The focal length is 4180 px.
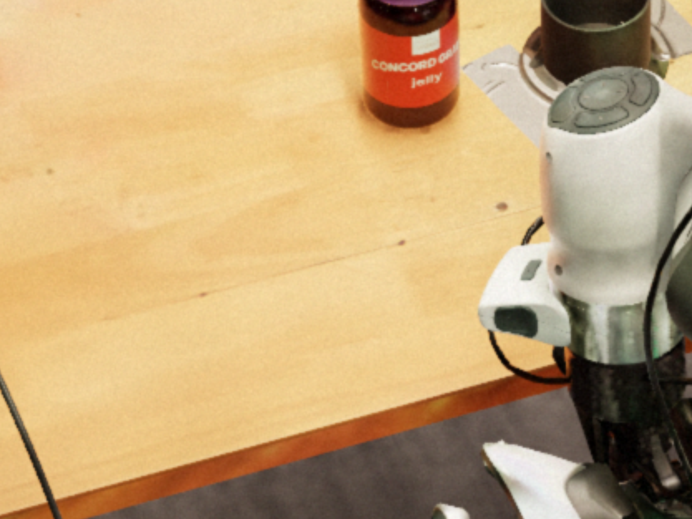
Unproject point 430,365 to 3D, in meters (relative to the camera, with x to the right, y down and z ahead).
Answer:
(0.058, 0.072, 2.847)

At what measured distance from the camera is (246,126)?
3012 mm

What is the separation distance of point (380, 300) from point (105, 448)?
0.227 metres

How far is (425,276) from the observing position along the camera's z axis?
290.5 centimetres

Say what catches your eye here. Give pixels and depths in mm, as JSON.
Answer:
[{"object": "jar", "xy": [394, 67], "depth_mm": 2956}]

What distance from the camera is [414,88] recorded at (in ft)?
9.740

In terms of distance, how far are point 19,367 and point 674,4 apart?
0.582 metres

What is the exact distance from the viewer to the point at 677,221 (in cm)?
253.3

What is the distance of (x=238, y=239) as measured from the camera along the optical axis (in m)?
2.935

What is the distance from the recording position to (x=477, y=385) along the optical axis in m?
2.835

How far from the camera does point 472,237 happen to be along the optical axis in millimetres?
2929

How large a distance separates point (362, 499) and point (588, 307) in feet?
4.367

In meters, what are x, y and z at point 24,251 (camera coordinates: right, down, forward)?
(-0.226, -0.006, 2.933)

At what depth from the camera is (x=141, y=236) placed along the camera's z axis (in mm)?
2940
